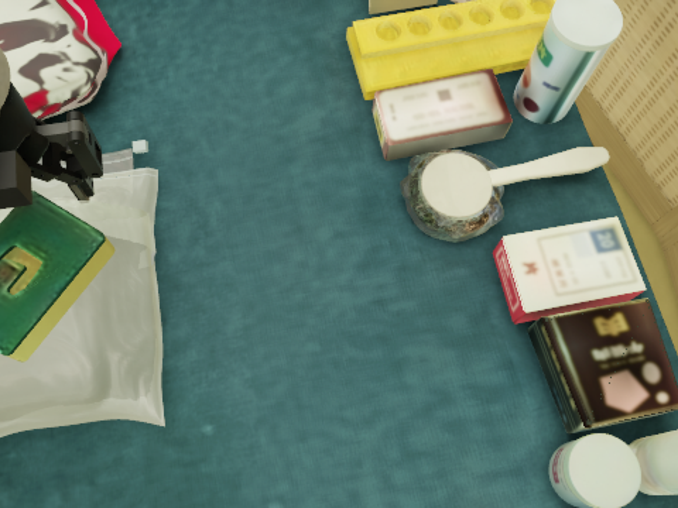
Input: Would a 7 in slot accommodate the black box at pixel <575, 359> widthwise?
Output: Yep
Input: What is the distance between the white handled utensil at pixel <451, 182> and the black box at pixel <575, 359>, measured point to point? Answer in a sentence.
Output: It comes to 7.1 in.
